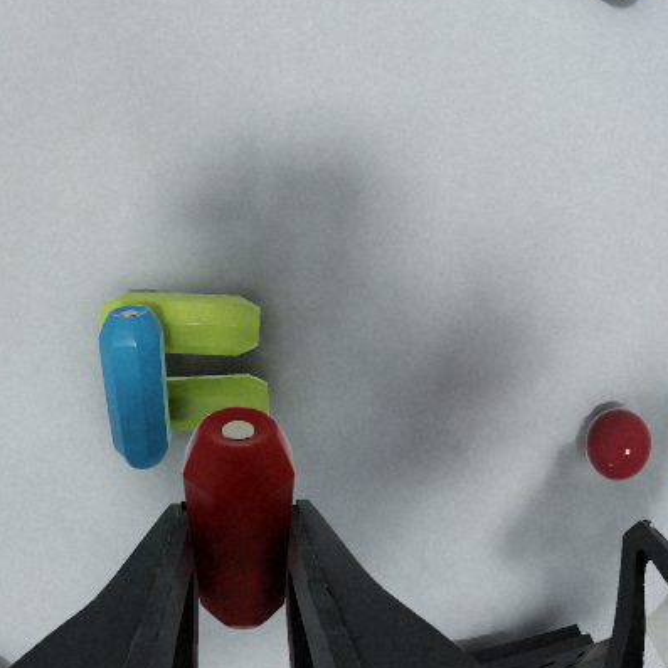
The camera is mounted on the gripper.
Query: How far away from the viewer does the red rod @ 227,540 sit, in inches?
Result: I'd say 2.8 inches.
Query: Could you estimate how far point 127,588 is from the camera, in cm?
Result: Maybe 5.2 centimeters.
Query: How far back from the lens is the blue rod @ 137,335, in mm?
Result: The camera is 121 millimeters from the blue rod @ 137,335.
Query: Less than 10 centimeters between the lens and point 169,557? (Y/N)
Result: Y.
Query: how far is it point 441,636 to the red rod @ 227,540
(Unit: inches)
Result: They're about 1.6 inches apart.
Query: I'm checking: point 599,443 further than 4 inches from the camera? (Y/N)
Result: Y.
